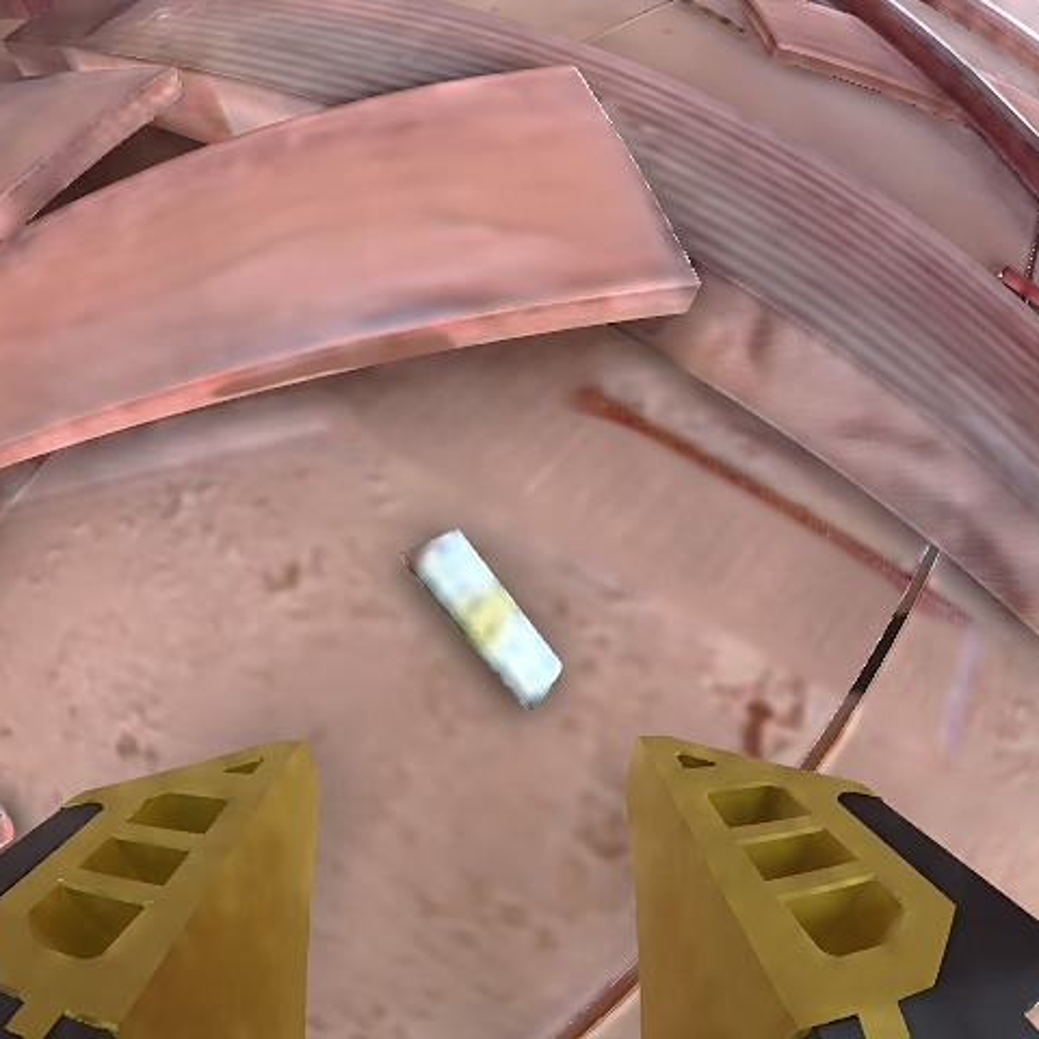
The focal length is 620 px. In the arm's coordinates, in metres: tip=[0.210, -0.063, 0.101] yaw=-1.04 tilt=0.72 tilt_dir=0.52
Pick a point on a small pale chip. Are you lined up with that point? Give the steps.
Small pale chip: pixel (451, 553)
Where the gripper would land if lowered vertically: (473, 745)
Offset right in the image ≈ -0.004 m
Offset up in the image ≈ 0.040 m
Image right, in the arm's axes = (cos(yaw), sin(yaw)) = (cos(-1.04), sin(-1.04)) = (0.506, -0.862)
Image up, in the arm's axes = (-sin(yaw), cos(yaw)) = (0.862, 0.506)
Move = offset right × image right + offset up × image up = -0.004 × (0.506, -0.862) + 0.040 × (0.862, 0.506) = (0.032, 0.024) m
Target = tip + move = (0.210, -0.063) + (0.032, 0.024) = (0.242, -0.039) m
Length of the move = √(0.032² + 0.024²) = 0.040 m
Lined up (within 0.02 m)? 0.040 ≥ 0.02, so no
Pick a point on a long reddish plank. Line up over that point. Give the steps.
Long reddish plank: pixel (345, 284)
Where the gripper would land if lowered vertically: (473, 745)
Offset right in the image ≈ -0.022 m
Offset up in the image ≈ 0.081 m
Image right, in the arm's axes = (cos(yaw), sin(yaw)) = (cos(-1.04), sin(-1.04)) = (0.506, -0.862)
Image up, in the arm's axes = (-sin(yaw), cos(yaw)) = (0.862, 0.506)
Move = offset right × image right + offset up × image up = -0.022 × (0.506, -0.862) + 0.081 × (0.862, 0.506) = (0.059, 0.060) m
Target = tip + move = (0.210, -0.063) + (0.059, 0.060) = (0.269, -0.003) m
Length of the move = √(0.059² + 0.060²) = 0.084 m
Lined up to begin with (within 0.02 m)? 0.084 ≥ 0.02, so no
